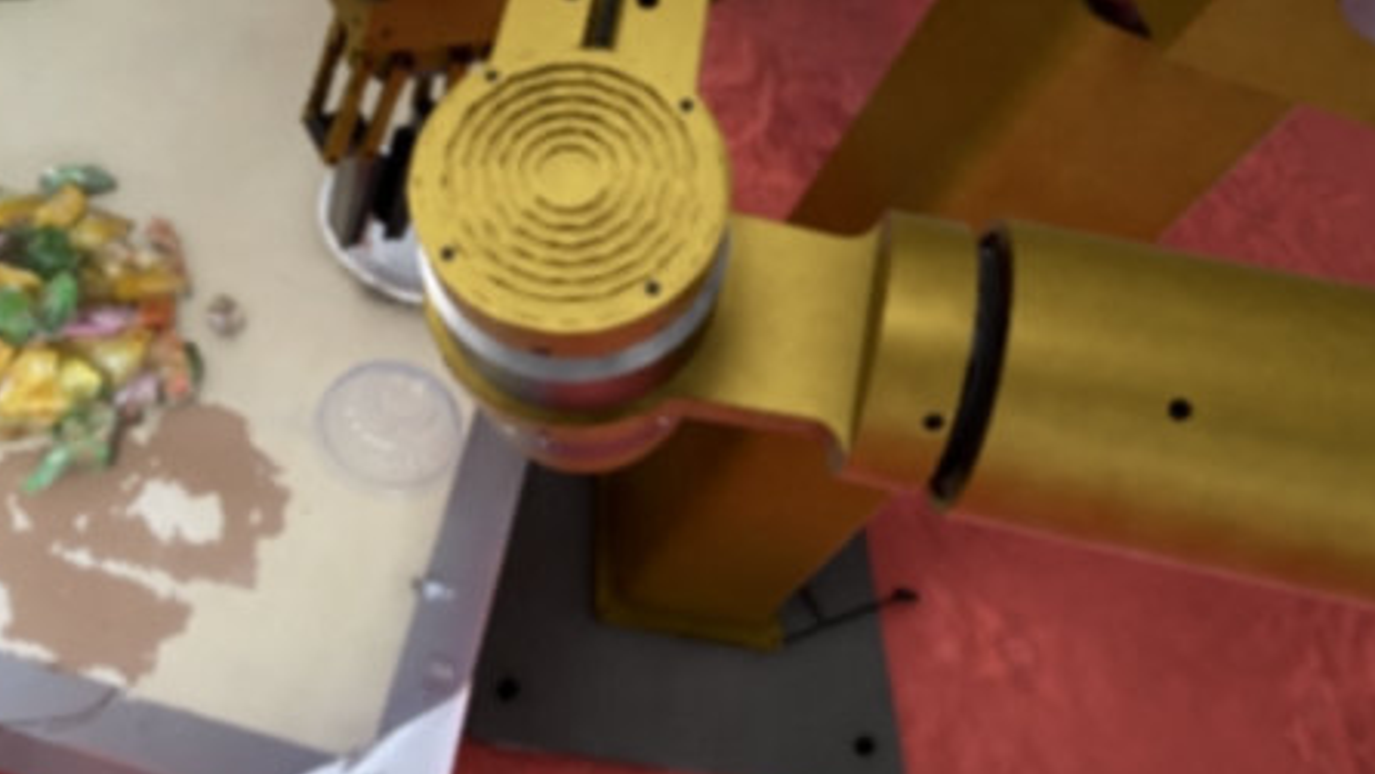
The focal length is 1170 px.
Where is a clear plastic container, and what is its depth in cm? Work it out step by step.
Position in the image: (405, 396)
Endpoints: (311, 431), (462, 431)
Span in the image = 462 - 311 = 151 px
Actual span ≈ 7.8 cm
Distance = focal length * actual span / span in the image = 1170 * 7.8 / 151 = 60.4 cm
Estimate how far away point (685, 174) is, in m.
0.267
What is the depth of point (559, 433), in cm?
31.4
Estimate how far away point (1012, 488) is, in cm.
28.8
